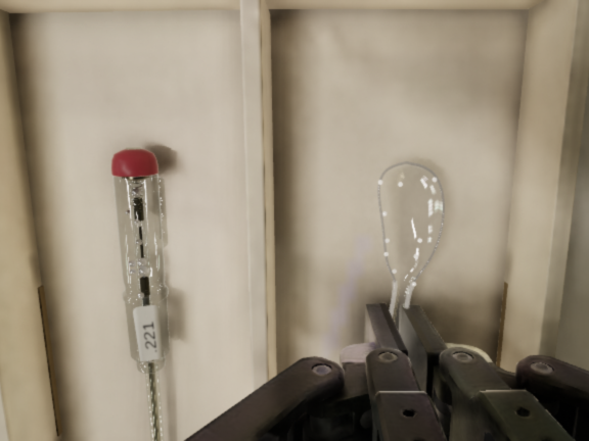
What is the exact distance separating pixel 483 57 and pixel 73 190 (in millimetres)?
148

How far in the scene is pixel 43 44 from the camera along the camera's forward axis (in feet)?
0.50

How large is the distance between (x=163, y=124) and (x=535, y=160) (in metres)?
0.12

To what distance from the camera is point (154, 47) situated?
6.00 inches

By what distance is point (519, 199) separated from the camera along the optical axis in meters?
0.16

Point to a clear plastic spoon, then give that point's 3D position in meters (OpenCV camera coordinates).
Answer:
(415,198), at (0.042, -0.008, 0.157)

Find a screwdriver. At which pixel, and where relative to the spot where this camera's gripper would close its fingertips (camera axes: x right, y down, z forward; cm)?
(138, 266), offset (-8.7, -2.5, -1.7)

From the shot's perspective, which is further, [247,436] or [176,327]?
[176,327]

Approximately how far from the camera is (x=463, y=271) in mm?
168

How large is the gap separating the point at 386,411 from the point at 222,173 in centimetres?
9.8

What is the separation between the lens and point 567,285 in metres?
0.17

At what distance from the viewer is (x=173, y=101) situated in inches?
6.14

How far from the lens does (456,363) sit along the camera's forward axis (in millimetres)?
120

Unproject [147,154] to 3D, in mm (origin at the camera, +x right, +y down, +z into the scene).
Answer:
(-47, -21, 148)

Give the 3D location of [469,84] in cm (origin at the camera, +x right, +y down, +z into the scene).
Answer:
(5.9, -4.6, 15.4)

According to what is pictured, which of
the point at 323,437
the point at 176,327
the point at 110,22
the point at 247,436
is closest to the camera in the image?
the point at 247,436

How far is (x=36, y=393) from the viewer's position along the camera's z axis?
0.549 ft

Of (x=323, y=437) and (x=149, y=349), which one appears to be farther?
(x=149, y=349)

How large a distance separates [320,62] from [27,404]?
156 millimetres
